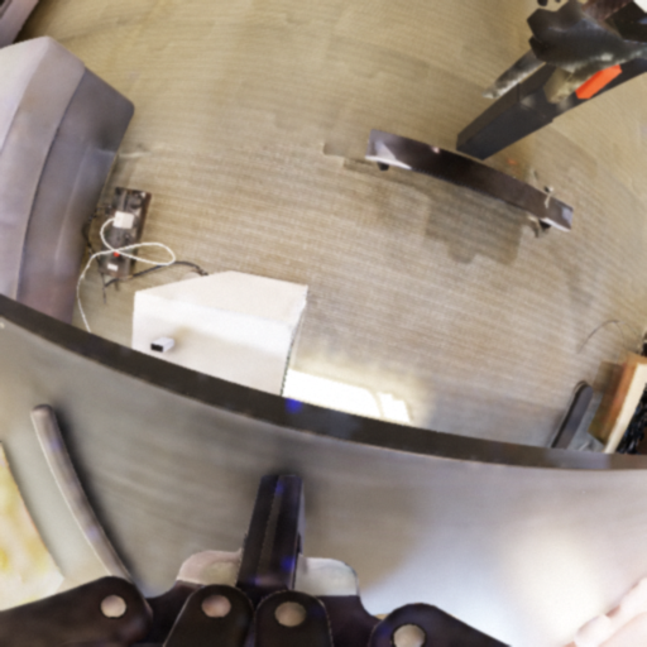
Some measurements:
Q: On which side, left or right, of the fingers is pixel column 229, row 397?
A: left
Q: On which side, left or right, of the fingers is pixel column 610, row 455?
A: right
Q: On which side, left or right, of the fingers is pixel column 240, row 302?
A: left
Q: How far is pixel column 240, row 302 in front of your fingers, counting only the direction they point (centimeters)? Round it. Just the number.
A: 33
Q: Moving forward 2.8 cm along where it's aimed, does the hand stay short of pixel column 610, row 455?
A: no
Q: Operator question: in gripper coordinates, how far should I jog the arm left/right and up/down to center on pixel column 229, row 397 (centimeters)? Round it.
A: left 1 and up 3
